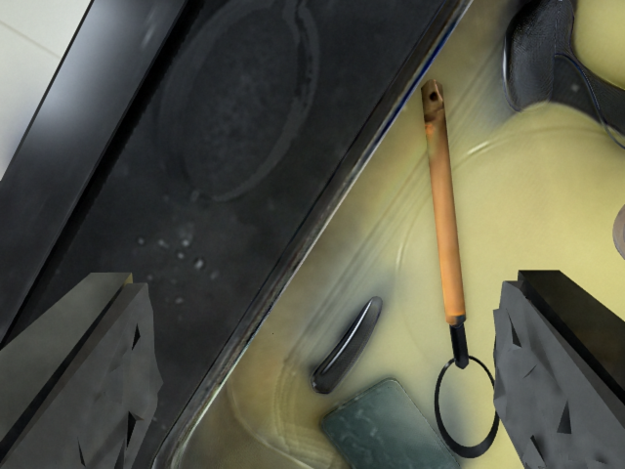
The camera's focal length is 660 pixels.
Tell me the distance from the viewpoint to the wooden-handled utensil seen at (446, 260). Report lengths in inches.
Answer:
18.5
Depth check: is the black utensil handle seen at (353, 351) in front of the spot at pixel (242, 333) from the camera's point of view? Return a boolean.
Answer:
false
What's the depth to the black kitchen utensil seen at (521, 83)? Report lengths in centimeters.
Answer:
43.8
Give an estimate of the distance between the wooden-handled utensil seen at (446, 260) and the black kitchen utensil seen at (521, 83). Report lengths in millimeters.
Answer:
131
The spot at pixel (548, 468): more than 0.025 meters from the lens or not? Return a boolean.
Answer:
true
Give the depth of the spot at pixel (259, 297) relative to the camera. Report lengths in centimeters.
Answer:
33.9
